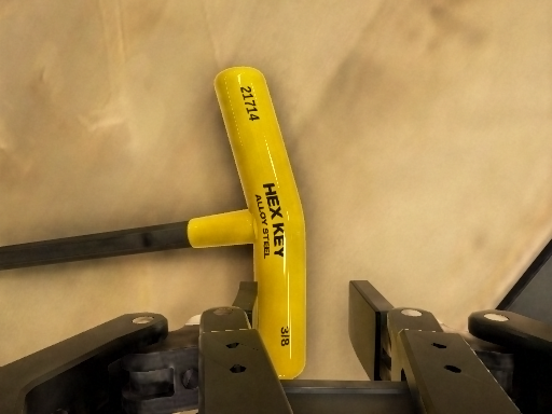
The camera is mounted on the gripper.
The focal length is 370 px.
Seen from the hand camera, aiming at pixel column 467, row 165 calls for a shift up.
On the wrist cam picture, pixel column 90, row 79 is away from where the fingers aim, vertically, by 9.9 centimeters up.
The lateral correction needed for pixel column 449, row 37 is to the right.
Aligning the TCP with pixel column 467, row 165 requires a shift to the right.
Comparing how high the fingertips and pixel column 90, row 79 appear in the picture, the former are lower.
